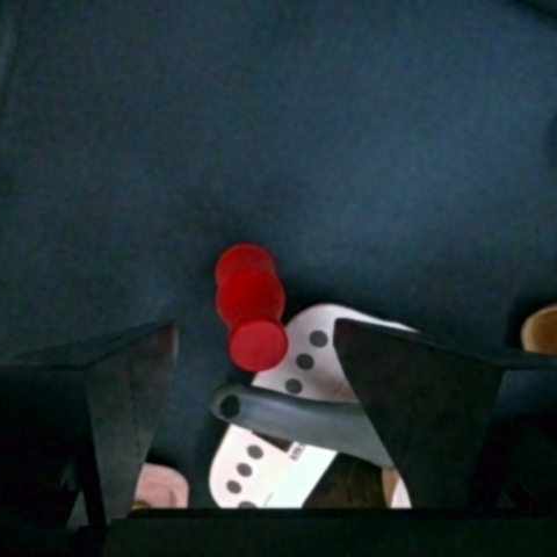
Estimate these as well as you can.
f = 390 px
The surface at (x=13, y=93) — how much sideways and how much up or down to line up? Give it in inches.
It needs 4.0 inches to the left and 3.2 inches up.
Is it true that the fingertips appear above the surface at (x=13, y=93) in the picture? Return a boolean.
False.
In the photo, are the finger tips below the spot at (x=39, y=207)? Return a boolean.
True.
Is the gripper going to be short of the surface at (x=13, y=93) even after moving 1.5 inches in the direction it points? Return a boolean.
true
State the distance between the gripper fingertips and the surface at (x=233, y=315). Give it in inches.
approx 0.4 inches
